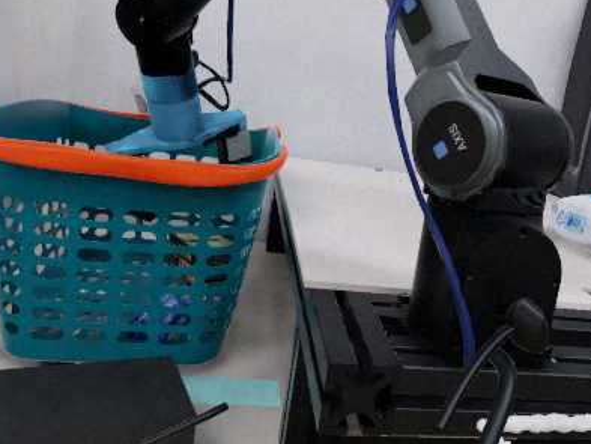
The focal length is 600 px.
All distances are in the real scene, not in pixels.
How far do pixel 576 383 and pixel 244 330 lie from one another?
416mm

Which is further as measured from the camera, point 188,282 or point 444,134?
point 188,282

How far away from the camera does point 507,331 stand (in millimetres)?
282

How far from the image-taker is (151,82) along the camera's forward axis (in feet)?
2.23

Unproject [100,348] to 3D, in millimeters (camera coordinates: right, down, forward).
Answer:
(-165, 108, 568)

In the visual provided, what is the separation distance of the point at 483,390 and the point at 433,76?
177 mm

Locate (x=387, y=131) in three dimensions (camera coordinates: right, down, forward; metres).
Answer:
(0.155, -0.152, 0.995)

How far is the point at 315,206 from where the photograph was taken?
0.65m

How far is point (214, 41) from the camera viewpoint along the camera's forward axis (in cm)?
94.6

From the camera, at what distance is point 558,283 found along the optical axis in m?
0.32

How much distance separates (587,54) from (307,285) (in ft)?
2.57

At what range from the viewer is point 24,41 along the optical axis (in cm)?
74.7

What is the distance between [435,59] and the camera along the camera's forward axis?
1.137 ft

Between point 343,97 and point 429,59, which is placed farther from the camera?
point 343,97

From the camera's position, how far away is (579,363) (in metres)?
0.35

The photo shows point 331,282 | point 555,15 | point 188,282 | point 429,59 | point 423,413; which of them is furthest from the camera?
point 555,15

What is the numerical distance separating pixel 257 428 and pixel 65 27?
64.5cm
